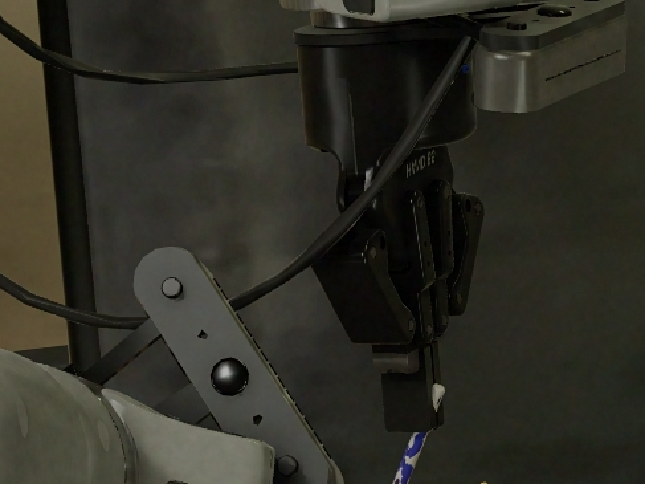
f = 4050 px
Seen from the camera, the spot at column 309, row 159 lies further off than the spot at column 233, row 474 by about 0.5 m.
The front-to-back separation from the spot at column 428, row 239 back to the spot at column 590, row 200 is 0.3 m.
The distance from the camera to the spot at column 521, row 150 comes out to 2.1 m.
The depth of the spot at column 480, row 188 is 2.0 m.
The picture puts the spot at column 476, row 139 at a depth of 2.1 m.
